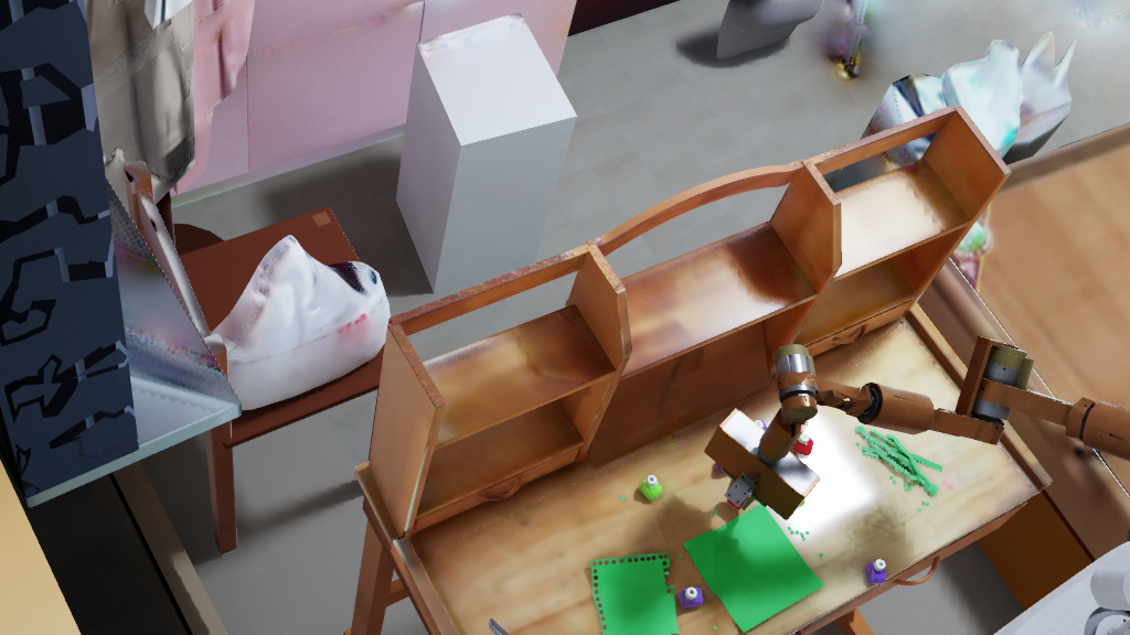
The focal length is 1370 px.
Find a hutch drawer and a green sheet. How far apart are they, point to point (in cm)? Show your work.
Hutch drawer: at (461, 505), depth ≈ 198.2 cm
Green sheet: at (733, 557), depth ≈ 204.6 cm
Difference in the image plane ≈ 40.9 cm
Depth difference = 204.6 − 198.2 = 6.4 cm
Distance = √(difference in the image plane² + depth difference²) = √(40.9² + 6.4²) = 41.4 cm
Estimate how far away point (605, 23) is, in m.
3.645
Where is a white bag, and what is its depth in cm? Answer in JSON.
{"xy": [300, 326], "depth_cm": 216.5}
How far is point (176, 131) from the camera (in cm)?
245.9
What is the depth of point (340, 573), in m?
2.735
